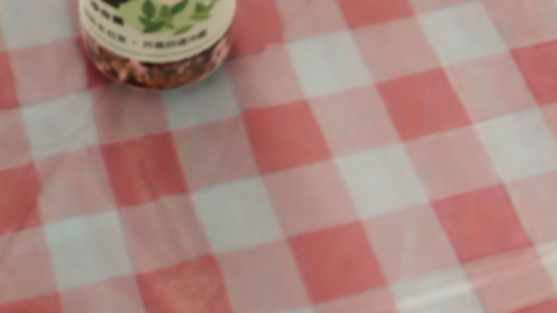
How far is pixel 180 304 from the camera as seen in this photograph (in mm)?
564

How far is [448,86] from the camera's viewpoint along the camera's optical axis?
63.2 centimetres

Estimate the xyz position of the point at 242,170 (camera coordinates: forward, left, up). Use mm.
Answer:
(602, 14, -6)

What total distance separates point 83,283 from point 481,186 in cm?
16.4

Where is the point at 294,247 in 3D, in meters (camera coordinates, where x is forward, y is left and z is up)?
(0.583, -0.006, -0.036)

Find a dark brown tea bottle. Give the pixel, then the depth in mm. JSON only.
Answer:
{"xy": [176, 28], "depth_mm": 584}

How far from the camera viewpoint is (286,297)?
0.570m

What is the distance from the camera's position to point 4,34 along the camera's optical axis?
635mm

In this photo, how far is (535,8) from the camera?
65.9cm

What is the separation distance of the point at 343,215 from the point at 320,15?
103 millimetres

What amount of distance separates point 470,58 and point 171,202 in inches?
5.79

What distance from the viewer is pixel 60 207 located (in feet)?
1.925

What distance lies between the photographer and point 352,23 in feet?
2.133

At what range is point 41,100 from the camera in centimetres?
61.6
